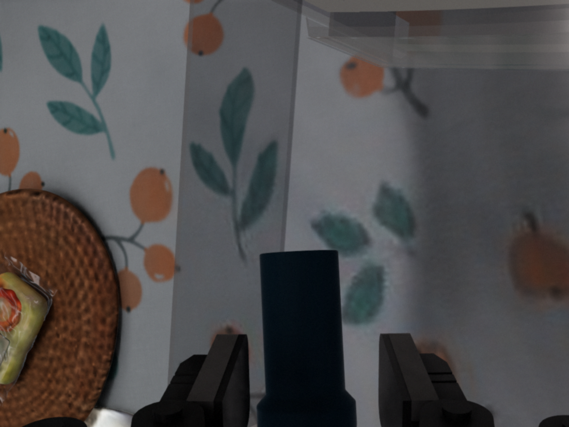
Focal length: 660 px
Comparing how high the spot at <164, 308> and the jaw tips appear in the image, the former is higher.
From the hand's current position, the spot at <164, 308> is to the left.
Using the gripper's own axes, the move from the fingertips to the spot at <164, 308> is 7.4 cm to the left, 4.0 cm down and 16.9 cm forward.
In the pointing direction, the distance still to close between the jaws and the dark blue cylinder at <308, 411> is 1.1 cm.
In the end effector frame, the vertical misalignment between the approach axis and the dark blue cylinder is 1.2 cm down.
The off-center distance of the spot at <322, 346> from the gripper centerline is 0.2 cm to the right.
